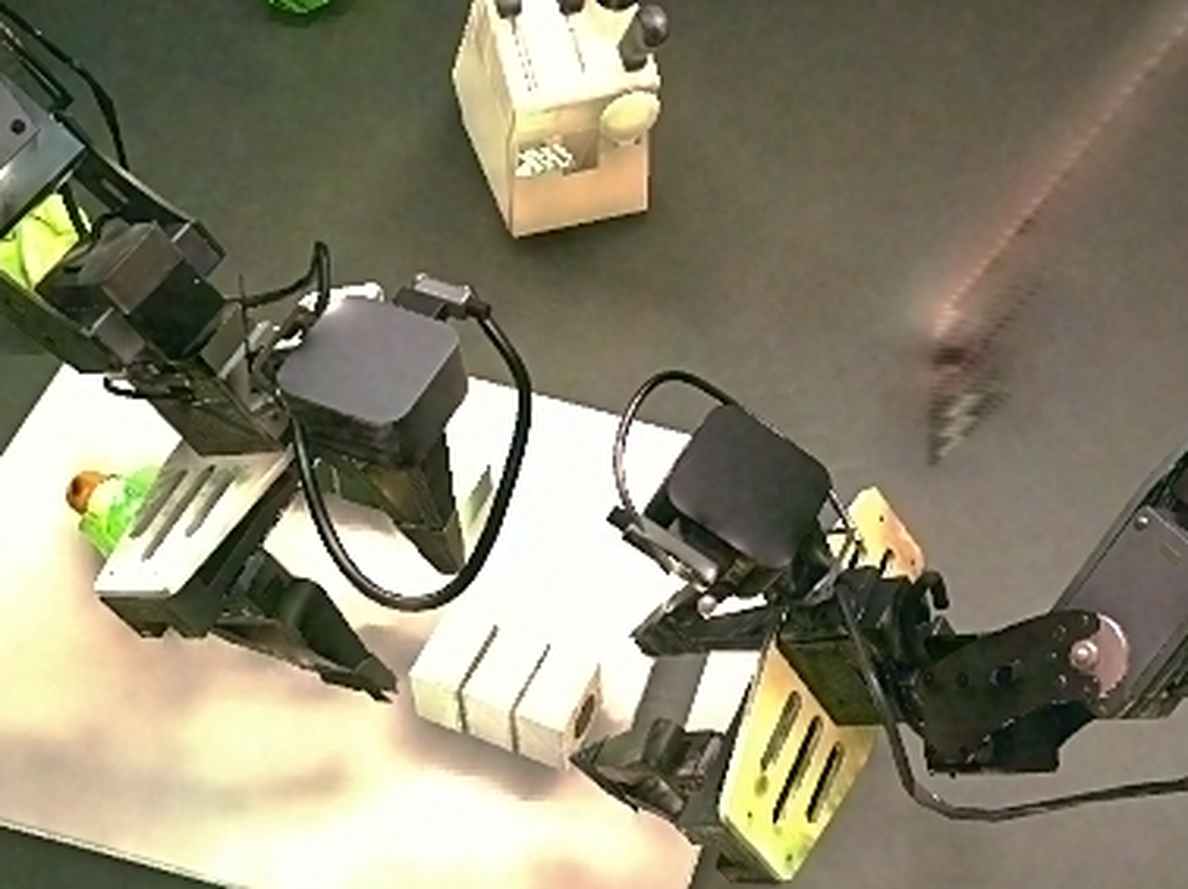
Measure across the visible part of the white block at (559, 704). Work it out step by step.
Real span: about 4.9 cm
Endpoints: (532, 759), (584, 657)
Span in the image = sqrt((584 - 532)^2 + (759 - 657)^2) = 114 px
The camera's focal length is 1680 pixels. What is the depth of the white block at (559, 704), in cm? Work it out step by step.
Distance = focal length * real span / span in the image = 1680 * 4.9 / 114 = 72.2 cm
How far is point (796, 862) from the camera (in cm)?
57.1
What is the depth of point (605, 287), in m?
0.851
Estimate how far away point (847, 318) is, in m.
0.855
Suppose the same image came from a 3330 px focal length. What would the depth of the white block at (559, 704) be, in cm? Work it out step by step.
Distance = focal length * real span / span in the image = 3330 * 4.9 / 114 = 143.1 cm
